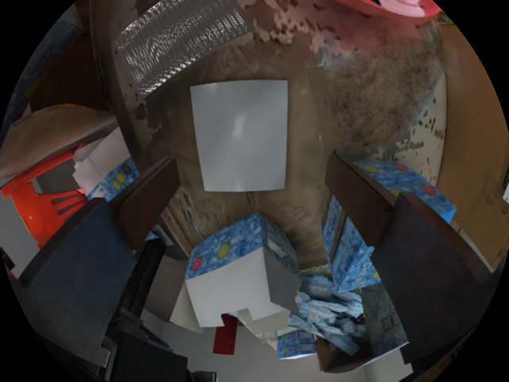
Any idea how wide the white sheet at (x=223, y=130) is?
15.2 centimeters
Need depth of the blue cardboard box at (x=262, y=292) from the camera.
26.0 centimeters
